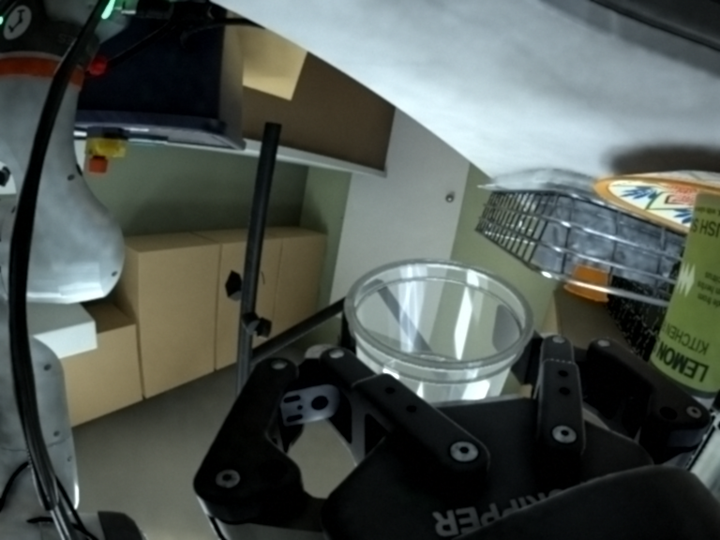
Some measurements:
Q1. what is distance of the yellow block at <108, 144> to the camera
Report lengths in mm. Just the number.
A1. 451

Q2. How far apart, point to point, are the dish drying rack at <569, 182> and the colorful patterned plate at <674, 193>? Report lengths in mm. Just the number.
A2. 124

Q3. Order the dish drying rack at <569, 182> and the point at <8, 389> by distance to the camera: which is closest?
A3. point at <8, 389>

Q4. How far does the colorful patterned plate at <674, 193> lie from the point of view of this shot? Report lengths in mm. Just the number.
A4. 217

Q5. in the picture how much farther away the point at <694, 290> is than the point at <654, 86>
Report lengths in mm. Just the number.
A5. 68

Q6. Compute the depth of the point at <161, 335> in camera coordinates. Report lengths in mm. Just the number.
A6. 1637

